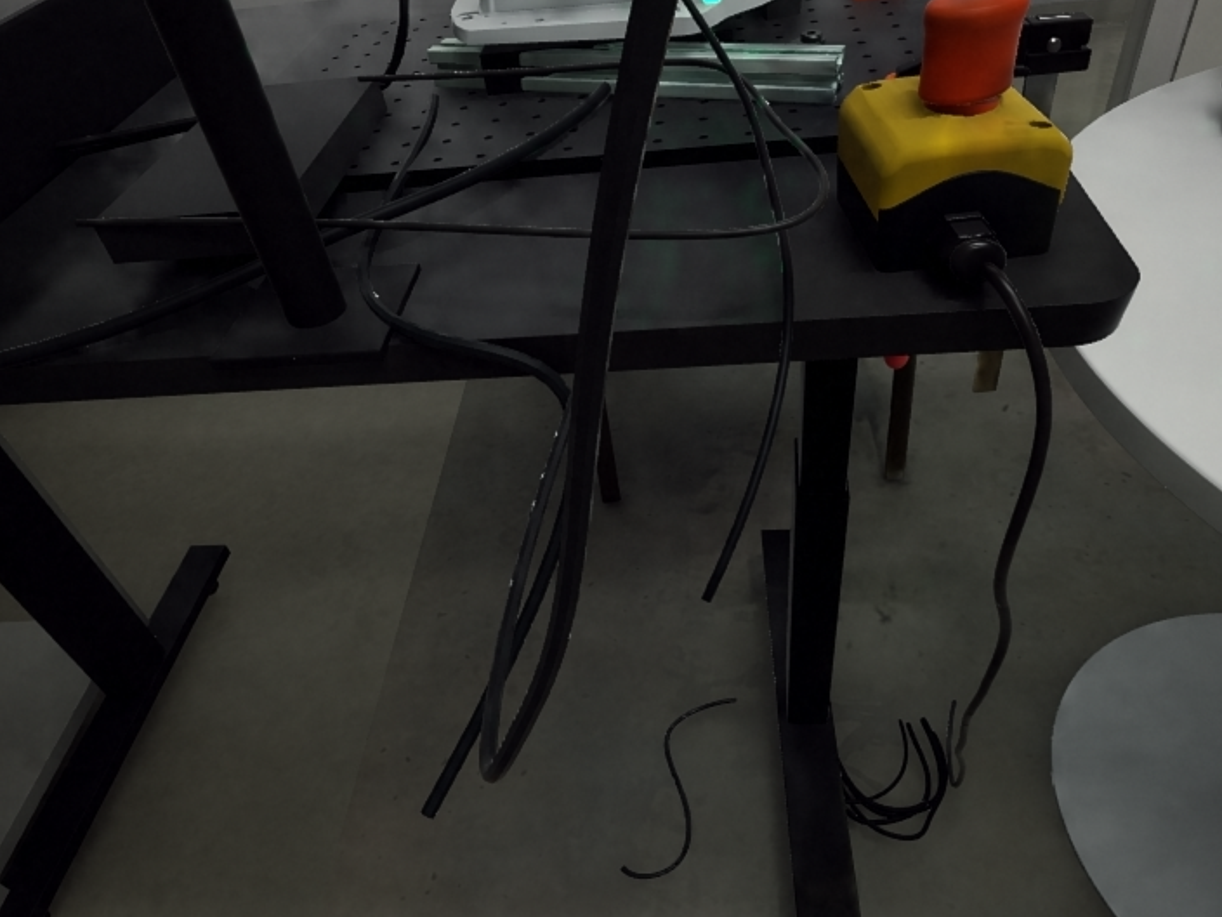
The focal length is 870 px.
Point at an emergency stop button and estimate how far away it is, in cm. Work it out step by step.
Pixel: (959, 184)
Endpoints: (838, 133), (1063, 133)
Apparent size = 1063 − 838 = 225 px
Real size ≈ 9.5 cm
Depth = focal length × real size / apparent size = 870 × 9.5 / 225 = 36.7 cm
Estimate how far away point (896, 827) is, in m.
1.057
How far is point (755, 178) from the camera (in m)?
0.463
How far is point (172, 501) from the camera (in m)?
1.656
